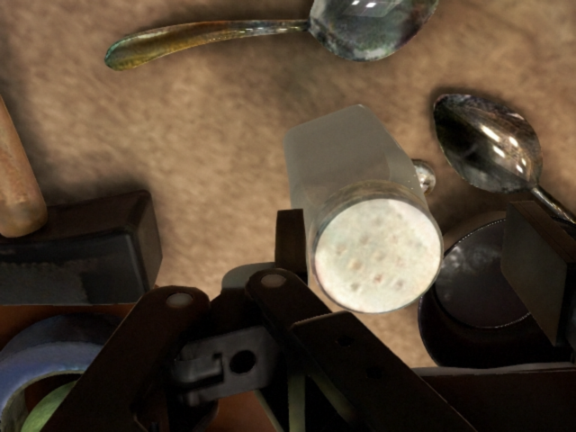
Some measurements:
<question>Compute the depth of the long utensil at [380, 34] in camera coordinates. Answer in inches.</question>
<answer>10.2 in</answer>
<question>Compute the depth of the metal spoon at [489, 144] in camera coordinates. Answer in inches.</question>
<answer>11.1 in</answer>
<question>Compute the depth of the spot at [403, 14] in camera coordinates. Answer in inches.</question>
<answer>10.1 in</answer>
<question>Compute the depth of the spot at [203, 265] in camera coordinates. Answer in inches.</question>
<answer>12.0 in</answer>
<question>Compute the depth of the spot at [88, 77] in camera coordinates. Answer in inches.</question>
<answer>10.6 in</answer>
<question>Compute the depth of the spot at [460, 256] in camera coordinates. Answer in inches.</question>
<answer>11.8 in</answer>
